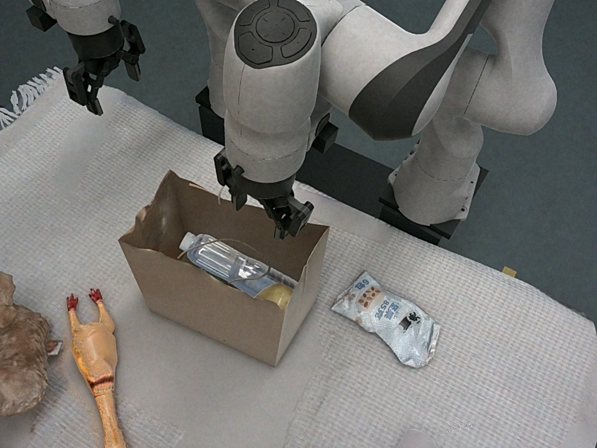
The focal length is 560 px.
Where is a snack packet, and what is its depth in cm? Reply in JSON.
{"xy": [396, 328], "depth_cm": 103.4}
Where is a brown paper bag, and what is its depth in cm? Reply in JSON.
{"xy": [168, 214], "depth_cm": 95.4}
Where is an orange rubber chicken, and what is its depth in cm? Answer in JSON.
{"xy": [91, 338], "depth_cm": 95.9}
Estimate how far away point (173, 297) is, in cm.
92.9
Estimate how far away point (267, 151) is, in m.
0.541
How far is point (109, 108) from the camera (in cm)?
130.8
